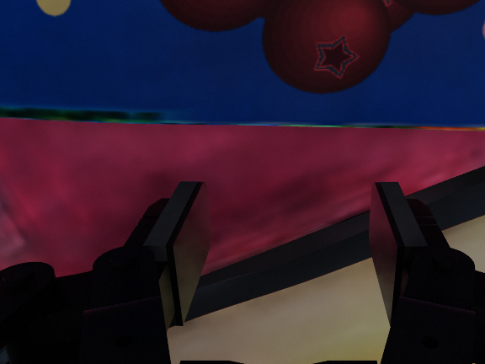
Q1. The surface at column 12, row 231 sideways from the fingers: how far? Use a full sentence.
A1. With respect to the gripper tips, the lateral displacement of the surface at column 12, row 231 is 10.1 centimeters left.

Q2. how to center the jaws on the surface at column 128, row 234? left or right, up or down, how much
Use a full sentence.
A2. In the plane at right angles to the fingers, the tool must move to align with the surface at column 128, row 234 by 5.9 centimeters left and 2.4 centimeters down.

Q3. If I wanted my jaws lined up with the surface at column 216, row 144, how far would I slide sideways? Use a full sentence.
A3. The off-center distance of the surface at column 216, row 144 from the gripper centerline is 2.5 centimeters left.

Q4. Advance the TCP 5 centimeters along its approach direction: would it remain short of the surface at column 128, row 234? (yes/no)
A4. No

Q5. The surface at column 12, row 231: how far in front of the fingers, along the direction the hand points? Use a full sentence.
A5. To be level with the surface at column 12, row 231, the gripper must still advance 3.1 centimeters.

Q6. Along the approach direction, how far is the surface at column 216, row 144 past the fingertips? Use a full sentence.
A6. Ignoring sideways offset, the surface at column 216, row 144 is ahead of the fingertips along the tool axis by 3.4 centimeters.

